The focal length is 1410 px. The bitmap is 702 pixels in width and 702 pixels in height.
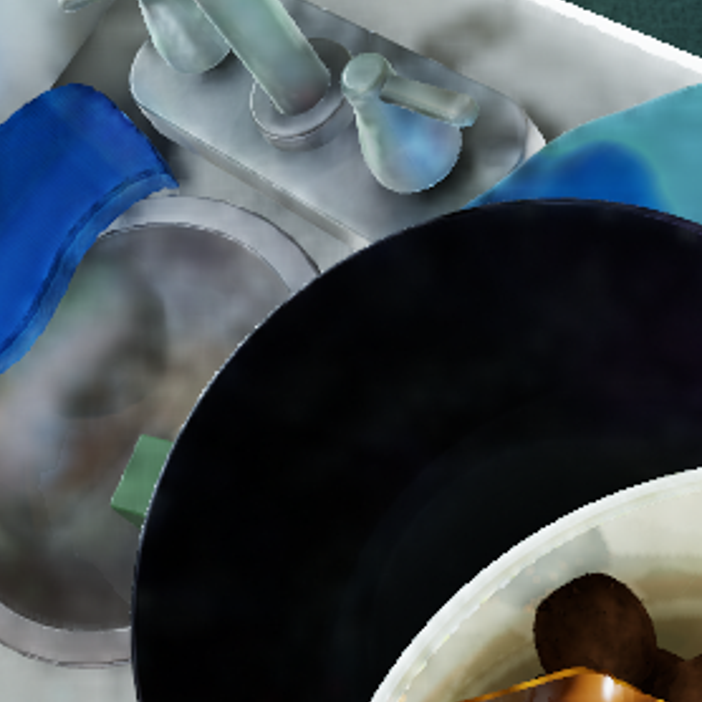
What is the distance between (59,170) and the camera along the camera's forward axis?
0.49 m

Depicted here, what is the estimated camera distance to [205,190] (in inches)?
19.20

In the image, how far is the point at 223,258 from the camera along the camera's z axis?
494 mm

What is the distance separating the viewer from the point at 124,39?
53.2 centimetres

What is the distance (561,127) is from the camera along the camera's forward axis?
0.44m

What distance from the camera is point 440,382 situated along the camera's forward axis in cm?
36.8

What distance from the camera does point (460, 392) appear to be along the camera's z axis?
1.210 feet

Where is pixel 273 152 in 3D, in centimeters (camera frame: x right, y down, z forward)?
(-2.5, -6.3, 46.0)

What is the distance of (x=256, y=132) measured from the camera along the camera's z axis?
0.47 metres

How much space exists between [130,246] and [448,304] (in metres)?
0.18

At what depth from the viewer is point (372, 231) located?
1.419ft

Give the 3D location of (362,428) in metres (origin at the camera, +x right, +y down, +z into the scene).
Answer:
(0.003, 0.020, 0.369)

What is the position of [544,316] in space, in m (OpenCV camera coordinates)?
(0.047, -0.008, 0.354)

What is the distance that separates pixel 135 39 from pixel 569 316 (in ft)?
0.81

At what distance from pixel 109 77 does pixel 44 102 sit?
3.2 centimetres
